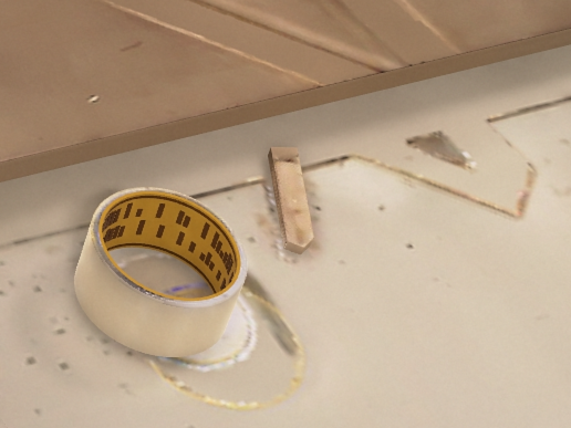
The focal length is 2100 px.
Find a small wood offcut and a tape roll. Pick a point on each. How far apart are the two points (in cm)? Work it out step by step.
Small wood offcut: pixel (294, 215), depth ~ 124.3 cm
Tape roll: pixel (112, 310), depth ~ 112.4 cm
Difference across the image ~ 11.1 cm
Depth difference = 124.3 - 112.4 = 11.9 cm
Total distance = sqrt(difference across the image**2 + depth difference**2) = sqrt(11.1**2 + 11.9**2) = 16.3 cm
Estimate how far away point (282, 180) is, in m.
1.261
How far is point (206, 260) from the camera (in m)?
1.181
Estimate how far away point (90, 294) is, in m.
1.134
